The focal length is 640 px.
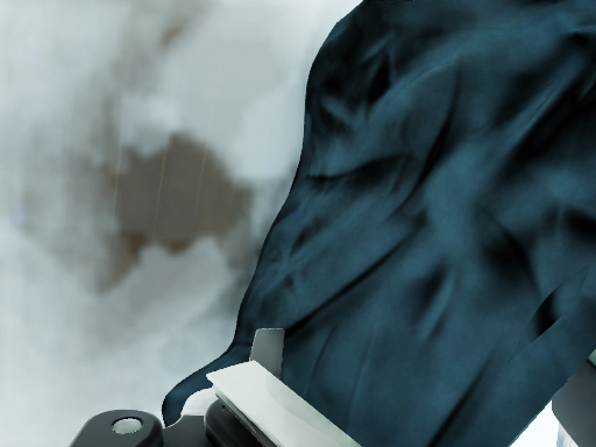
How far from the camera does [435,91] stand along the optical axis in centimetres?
16.0

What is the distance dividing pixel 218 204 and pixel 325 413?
6.4cm

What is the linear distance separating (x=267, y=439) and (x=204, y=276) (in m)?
0.09

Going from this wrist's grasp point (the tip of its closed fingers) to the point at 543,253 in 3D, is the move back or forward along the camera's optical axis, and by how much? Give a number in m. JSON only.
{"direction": "back", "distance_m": 0.035}

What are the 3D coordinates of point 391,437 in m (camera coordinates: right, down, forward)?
(0.021, 0.047, 0.142)

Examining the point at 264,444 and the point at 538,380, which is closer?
the point at 264,444

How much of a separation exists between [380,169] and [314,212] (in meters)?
0.02

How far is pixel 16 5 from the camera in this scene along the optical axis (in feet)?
0.41

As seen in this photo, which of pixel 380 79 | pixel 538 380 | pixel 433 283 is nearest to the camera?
pixel 538 380

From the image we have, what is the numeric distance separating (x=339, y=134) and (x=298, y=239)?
0.03 metres

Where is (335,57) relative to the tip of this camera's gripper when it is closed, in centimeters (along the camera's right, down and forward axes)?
(-2.0, -8.1, 0.9)

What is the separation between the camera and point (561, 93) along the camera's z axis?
0.14m

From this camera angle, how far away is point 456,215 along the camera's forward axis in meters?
0.15

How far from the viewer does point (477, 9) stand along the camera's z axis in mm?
162

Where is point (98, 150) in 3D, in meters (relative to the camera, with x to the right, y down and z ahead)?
(-0.046, -0.017, 0.146)

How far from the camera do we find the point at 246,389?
109 mm

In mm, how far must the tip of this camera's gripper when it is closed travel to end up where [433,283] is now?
29

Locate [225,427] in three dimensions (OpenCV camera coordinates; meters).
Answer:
(-0.012, 0.035, 0.110)

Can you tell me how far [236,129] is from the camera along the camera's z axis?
178 millimetres

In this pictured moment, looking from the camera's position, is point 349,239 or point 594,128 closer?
point 594,128

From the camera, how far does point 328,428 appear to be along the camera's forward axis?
0.318 ft

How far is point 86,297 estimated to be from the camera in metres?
0.15

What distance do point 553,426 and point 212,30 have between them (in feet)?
1.63

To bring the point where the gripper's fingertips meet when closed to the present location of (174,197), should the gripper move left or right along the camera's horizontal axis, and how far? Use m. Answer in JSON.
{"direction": "left", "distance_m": 0.063}

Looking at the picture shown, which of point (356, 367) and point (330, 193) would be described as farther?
point (330, 193)

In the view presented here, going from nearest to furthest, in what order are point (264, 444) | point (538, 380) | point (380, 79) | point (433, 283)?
1. point (264, 444)
2. point (538, 380)
3. point (433, 283)
4. point (380, 79)
